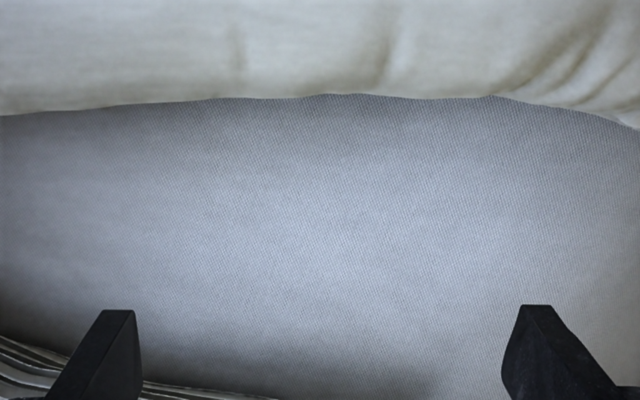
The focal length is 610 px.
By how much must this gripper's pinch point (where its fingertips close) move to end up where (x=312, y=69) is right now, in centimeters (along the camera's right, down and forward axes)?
(-0.3, -7.5, 6.7)

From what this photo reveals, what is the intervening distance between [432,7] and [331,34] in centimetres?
3.4

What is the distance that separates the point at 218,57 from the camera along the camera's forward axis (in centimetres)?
21.2

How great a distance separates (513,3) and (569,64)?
0.04 meters

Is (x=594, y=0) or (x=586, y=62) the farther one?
(x=586, y=62)

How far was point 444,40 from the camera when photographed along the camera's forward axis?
0.21m

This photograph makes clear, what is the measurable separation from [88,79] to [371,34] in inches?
4.11

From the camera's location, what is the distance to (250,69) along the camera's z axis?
219 mm

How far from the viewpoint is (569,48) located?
0.21 metres

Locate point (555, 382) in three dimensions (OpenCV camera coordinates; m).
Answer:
(0.045, 0.035, 0.116)

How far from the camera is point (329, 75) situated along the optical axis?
22.1 cm

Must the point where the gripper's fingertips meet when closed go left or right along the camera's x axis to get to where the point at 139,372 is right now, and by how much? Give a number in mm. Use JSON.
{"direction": "left", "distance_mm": 41}

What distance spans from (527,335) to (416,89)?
12.5cm

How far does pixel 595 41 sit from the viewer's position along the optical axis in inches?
8.38

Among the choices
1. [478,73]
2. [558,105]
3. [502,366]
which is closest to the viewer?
[502,366]

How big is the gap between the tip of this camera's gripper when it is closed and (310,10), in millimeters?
102

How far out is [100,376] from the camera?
0.11 meters

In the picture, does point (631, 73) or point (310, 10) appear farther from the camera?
point (631, 73)

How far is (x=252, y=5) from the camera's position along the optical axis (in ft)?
0.65

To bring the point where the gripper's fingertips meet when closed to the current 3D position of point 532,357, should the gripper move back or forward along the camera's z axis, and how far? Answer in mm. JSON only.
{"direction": "back", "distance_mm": 23}

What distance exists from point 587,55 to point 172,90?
0.15 meters

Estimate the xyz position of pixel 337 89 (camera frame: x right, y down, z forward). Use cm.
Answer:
(0.7, -4.3, 23.4)

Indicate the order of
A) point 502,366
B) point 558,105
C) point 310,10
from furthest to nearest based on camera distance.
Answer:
point 558,105 > point 310,10 > point 502,366

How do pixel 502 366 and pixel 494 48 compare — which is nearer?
pixel 502 366

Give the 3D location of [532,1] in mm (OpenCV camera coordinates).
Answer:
(68, -64, 196)

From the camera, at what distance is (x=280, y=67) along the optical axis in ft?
0.71
